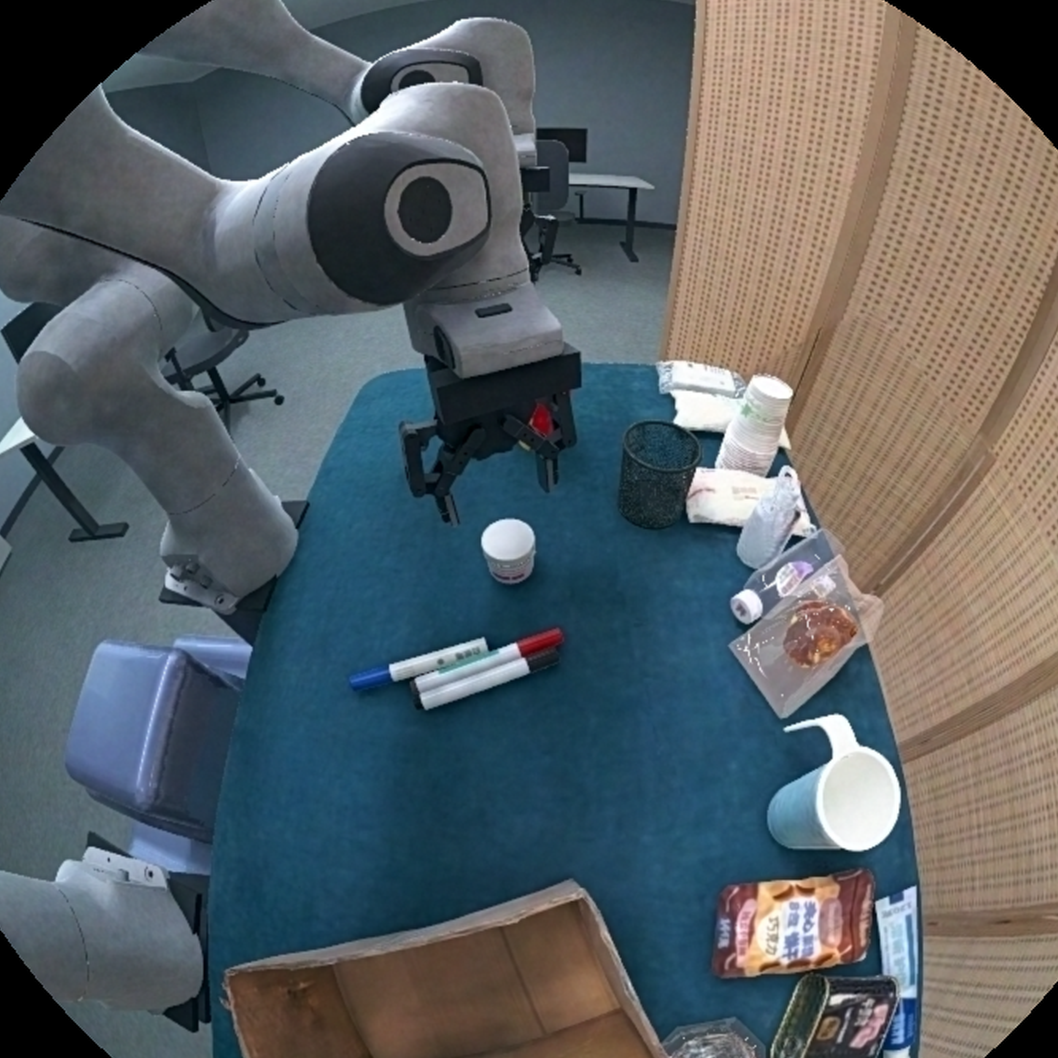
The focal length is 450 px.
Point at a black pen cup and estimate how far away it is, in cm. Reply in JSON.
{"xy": [663, 505], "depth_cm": 49.0}
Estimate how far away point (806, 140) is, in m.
0.543
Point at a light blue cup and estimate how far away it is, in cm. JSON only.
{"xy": [861, 804], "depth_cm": 27.3}
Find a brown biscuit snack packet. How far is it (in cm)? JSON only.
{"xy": [782, 918], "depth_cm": 24.2}
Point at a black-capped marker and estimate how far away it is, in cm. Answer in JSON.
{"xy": [496, 675], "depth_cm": 40.4}
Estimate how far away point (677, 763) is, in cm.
36.9
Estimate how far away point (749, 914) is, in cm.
24.9
